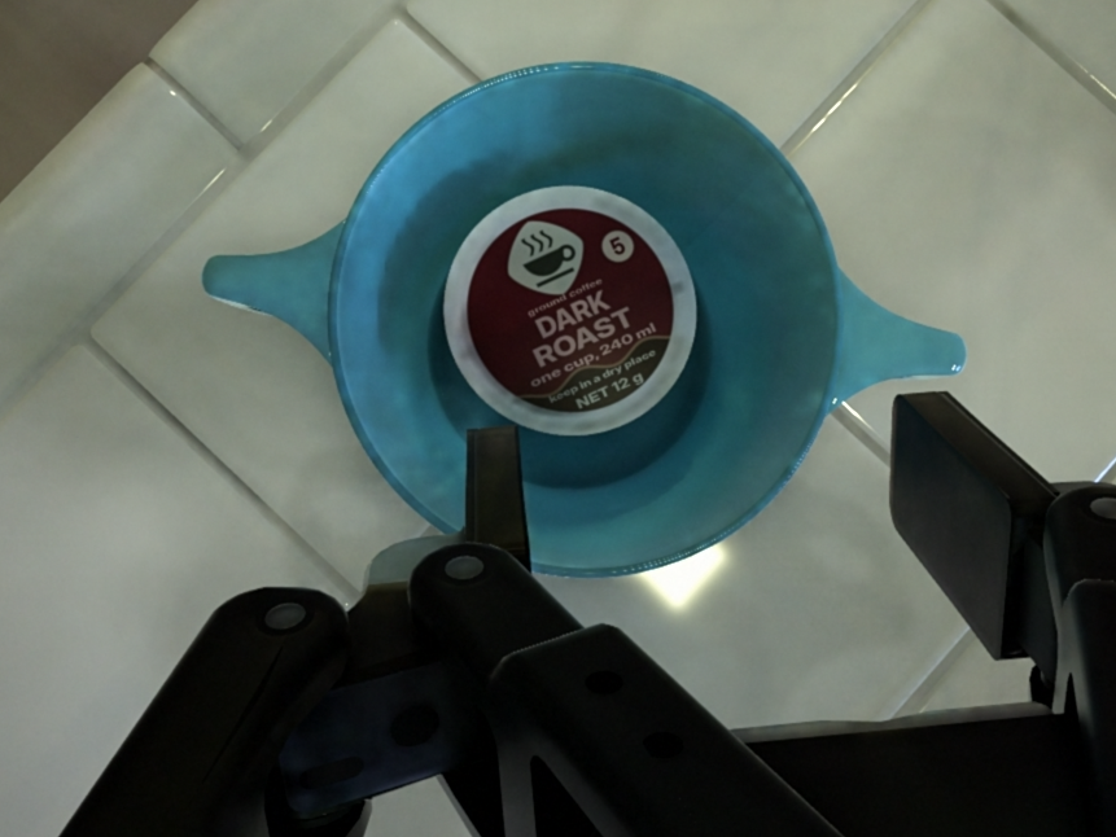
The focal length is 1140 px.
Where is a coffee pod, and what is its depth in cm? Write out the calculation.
Position in the image: (608, 299)
Edges: (443, 310), (696, 310)
Apparent span = 696 - 443 = 253 px
Real span ~ 5.0 cm
Distance from the camera = focal length * real span / apparent span = 1140 * 5.0 / 253 = 22.5 cm
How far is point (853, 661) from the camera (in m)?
0.271
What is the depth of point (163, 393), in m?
0.275
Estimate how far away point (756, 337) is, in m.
0.246
